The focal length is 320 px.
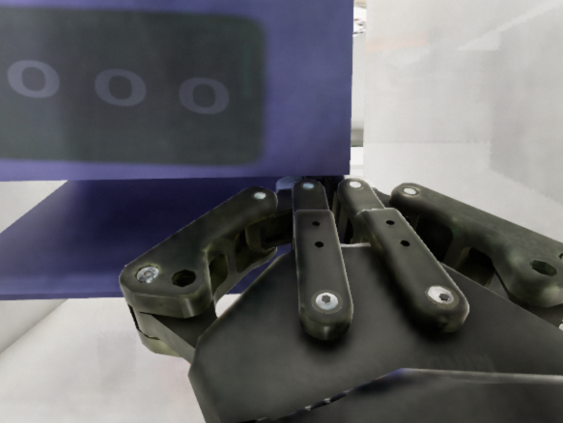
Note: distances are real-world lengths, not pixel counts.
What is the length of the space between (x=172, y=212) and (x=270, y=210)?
0.334 ft

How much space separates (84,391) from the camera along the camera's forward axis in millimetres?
169

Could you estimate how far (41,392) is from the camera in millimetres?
168

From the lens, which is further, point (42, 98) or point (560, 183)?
point (560, 183)

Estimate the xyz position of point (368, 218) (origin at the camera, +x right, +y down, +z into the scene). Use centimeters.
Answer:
(2.5, 0.2, 9.6)

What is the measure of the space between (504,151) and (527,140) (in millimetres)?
13

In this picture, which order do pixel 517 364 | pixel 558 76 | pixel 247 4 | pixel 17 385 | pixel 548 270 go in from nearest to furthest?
1. pixel 517 364
2. pixel 548 270
3. pixel 247 4
4. pixel 558 76
5. pixel 17 385

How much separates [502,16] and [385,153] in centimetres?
13.7

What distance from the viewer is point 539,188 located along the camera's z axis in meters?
0.14

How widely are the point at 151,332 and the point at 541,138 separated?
16.9 cm

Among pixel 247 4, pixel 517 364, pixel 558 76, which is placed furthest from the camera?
pixel 558 76

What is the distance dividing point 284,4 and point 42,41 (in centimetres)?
8.5

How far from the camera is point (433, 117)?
0.717ft

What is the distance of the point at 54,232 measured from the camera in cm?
17.3

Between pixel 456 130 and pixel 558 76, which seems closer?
pixel 558 76

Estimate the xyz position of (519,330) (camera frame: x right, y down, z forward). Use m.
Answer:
(0.052, 0.026, 0.073)

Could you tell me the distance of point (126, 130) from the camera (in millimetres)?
116

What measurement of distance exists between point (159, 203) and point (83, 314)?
0.428ft

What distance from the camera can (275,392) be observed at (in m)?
0.06

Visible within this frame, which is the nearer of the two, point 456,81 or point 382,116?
point 456,81

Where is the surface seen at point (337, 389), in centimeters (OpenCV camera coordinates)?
(1.0, 3.3, 6.1)

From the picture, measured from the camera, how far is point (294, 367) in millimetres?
64

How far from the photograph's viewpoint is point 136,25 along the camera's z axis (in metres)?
0.11
